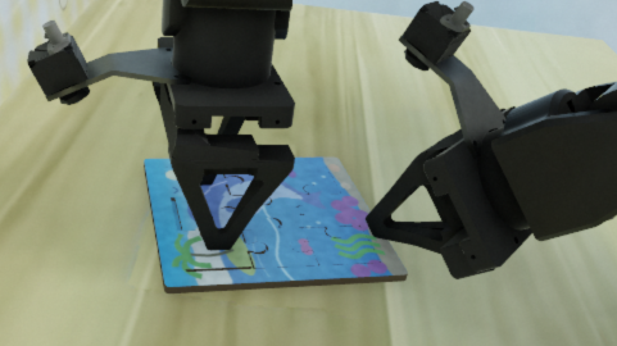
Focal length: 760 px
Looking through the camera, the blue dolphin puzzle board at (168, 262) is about 0.44 m away.
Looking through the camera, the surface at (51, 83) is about 0.40 m away.
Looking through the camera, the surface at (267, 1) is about 0.39 m away.
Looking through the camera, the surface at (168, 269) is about 0.43 m away.
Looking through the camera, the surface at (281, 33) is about 0.43 m away.
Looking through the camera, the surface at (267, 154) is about 0.41 m away.
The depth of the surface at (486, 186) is 0.40 m.
